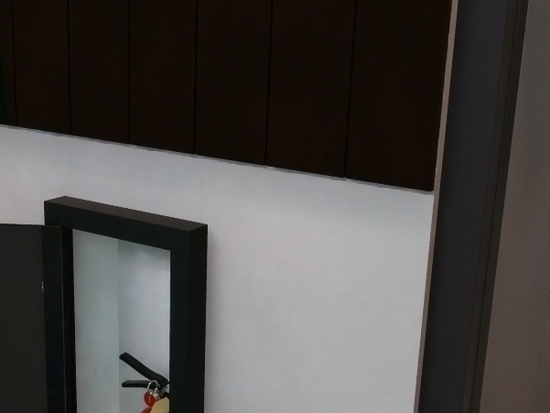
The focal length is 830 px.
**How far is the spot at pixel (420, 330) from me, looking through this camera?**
44.0 in

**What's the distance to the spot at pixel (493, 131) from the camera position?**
40.9 in

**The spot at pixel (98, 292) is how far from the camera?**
58.1 in

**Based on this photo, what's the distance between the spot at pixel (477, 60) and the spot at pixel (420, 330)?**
14.3 in

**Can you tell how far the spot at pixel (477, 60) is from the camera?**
40.6 in

